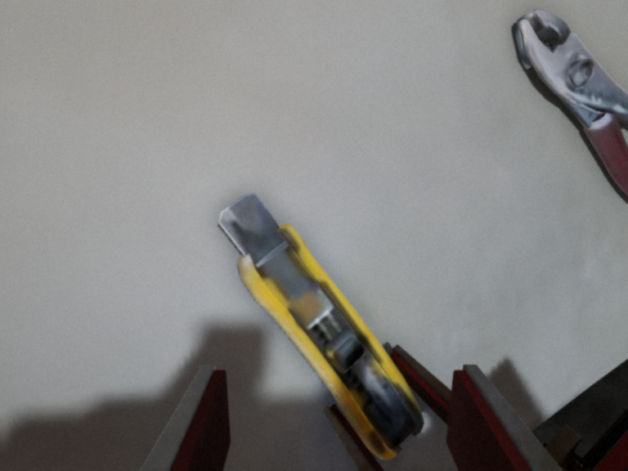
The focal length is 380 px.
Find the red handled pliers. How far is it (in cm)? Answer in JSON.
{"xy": [571, 68], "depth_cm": 22.2}
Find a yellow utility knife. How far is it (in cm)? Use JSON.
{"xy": [334, 353], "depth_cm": 17.8}
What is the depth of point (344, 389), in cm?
18.3
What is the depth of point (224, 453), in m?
0.098
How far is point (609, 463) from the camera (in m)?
0.132
